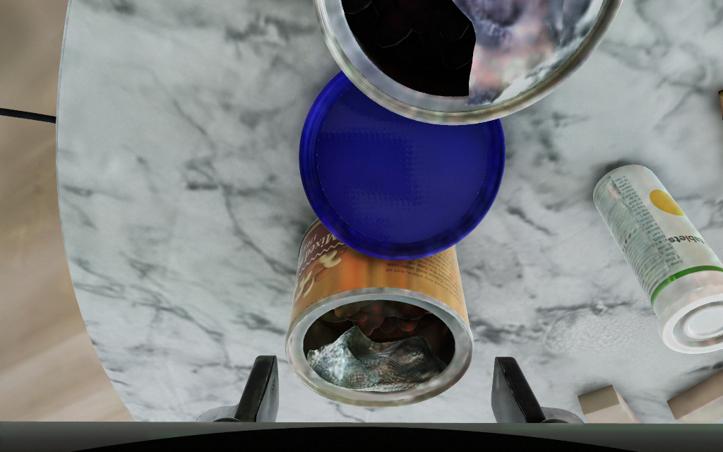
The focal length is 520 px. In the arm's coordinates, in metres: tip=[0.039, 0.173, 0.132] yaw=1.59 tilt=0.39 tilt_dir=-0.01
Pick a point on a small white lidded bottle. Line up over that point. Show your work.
Small white lidded bottle: at (675, 254)
Where the gripper would land: (380, 252)
Gap right in the picture ≈ 0.111 m
Gap up in the picture ≈ 0.031 m
Picture right, in the arm's axes = (cos(yaw), sin(yaw)) = (cos(1.59), sin(1.59)) = (-0.019, 1.000)
Picture up, in the arm's axes = (-sin(yaw), cos(yaw)) = (-1.000, -0.019)
Move = gap right × picture right + gap up × picture up = 0.111 × (-0.019, 1.000) + 0.031 × (-1.000, -0.019) = (-0.033, 0.110) m
Goal = tip + move = (0.039, 0.173) + (-0.033, 0.110) = (0.006, 0.283) m
Distance to move = √((-0.033)² + 0.110²) = 0.115 m
Already lined up (within 0.02 m)? 0.115 ≥ 0.02, so no
